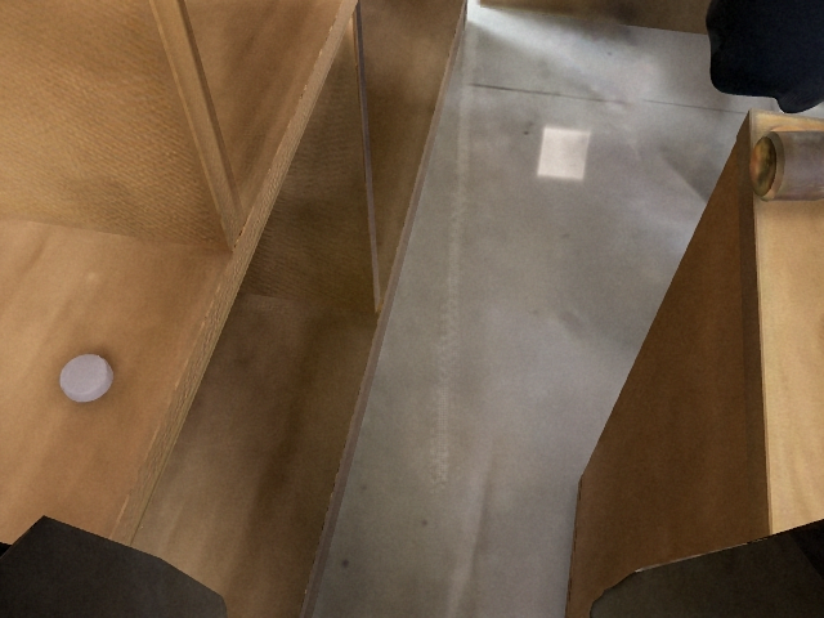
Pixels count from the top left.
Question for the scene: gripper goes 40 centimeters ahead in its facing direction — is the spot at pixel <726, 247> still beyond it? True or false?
False.

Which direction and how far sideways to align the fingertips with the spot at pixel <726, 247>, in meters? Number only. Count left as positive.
-0.138

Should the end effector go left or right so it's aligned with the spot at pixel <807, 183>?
right

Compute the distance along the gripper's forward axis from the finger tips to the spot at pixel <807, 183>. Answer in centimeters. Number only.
18.7

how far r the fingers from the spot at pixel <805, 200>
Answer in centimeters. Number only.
24.7

